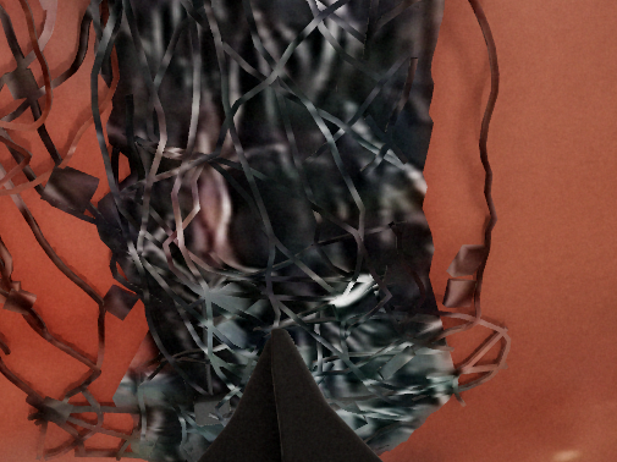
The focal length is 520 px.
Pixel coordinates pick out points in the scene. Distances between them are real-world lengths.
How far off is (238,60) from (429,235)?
6.9 centimetres

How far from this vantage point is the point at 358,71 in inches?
4.35

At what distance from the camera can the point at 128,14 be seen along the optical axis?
0.305 feet

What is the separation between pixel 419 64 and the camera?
4.44 inches

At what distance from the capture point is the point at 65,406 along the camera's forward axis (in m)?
0.151

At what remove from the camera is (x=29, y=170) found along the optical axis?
4.47 inches

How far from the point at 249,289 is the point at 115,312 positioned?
1.46 inches

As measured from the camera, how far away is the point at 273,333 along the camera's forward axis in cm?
10.6

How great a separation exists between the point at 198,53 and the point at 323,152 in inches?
1.33

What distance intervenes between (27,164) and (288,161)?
0.192ft

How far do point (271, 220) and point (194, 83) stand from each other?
39 millimetres

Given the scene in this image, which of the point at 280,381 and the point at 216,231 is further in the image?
the point at 216,231

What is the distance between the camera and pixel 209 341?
13.7 cm

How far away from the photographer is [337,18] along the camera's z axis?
0.101 meters

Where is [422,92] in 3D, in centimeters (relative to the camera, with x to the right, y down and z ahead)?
(2.5, -3.1, 11.6)

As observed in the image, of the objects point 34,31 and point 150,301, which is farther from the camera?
point 150,301

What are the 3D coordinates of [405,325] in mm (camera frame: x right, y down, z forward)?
(28, 28, 155)

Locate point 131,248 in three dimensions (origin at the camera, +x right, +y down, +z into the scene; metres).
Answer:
(-0.043, 0.004, 0.125)

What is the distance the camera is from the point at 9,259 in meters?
0.124

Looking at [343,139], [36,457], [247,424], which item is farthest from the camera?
[36,457]

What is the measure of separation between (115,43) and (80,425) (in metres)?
0.115

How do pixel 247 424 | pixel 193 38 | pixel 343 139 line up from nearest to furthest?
pixel 247 424 → pixel 193 38 → pixel 343 139
